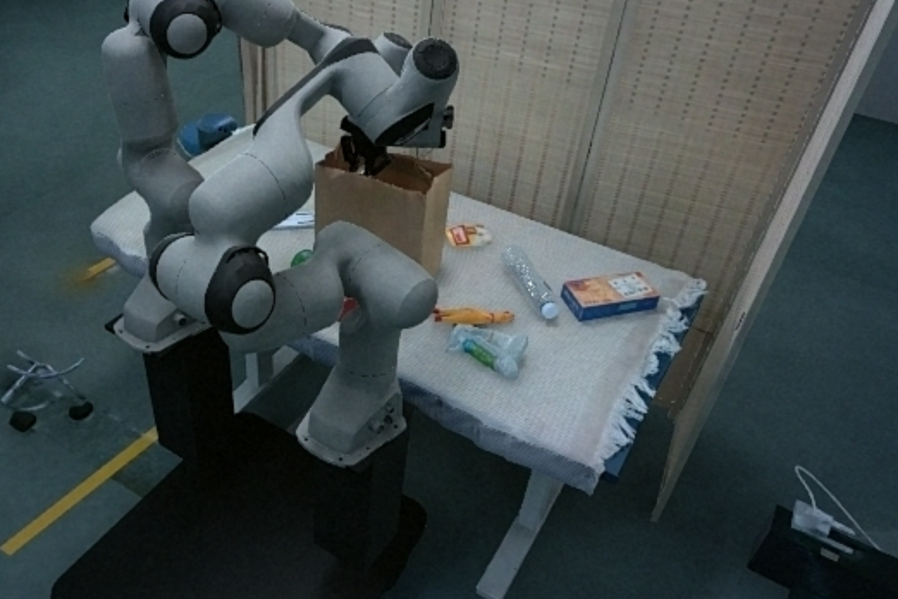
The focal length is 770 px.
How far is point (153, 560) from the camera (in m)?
1.883
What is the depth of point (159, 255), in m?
1.092
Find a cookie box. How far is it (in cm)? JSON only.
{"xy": [632, 298], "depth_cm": 176.9}
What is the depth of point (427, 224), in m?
1.705
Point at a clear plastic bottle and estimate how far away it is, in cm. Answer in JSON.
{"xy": [518, 262], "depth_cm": 184.2}
